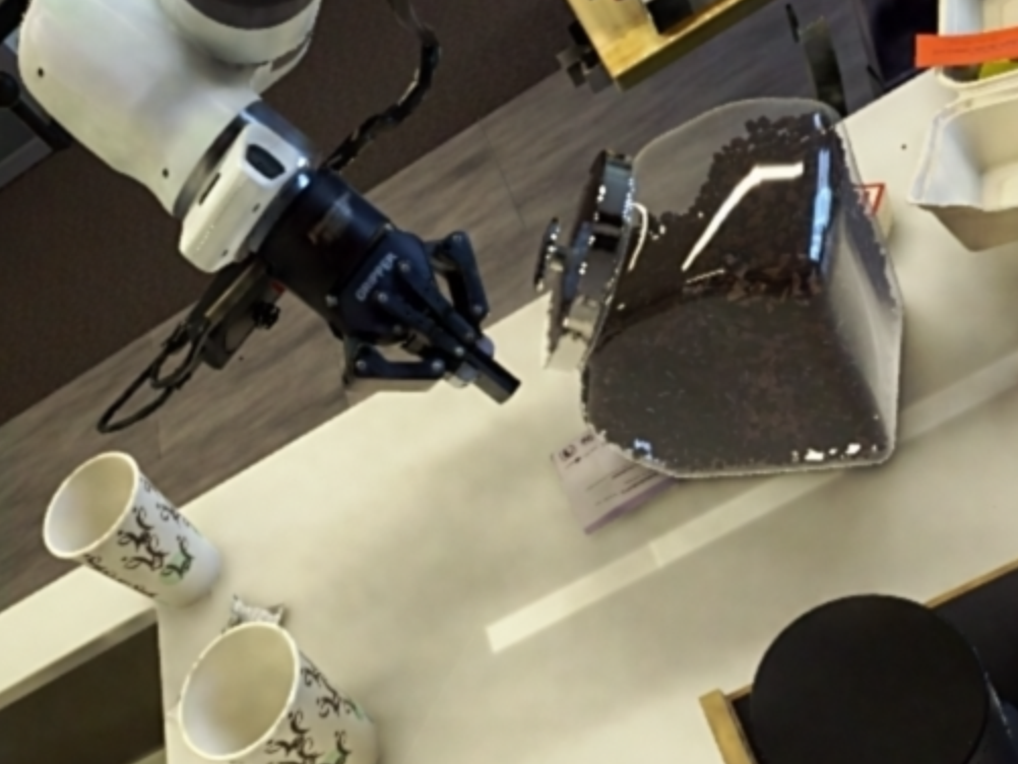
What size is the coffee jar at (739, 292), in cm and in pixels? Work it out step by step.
Real size ≈ 21.8 cm
Edge pixels: (739, 102), (739, 475)
Size in pixels = 475 - 102 = 373 px
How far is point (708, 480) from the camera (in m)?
0.75
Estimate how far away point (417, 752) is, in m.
0.75
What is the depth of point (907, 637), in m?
0.35
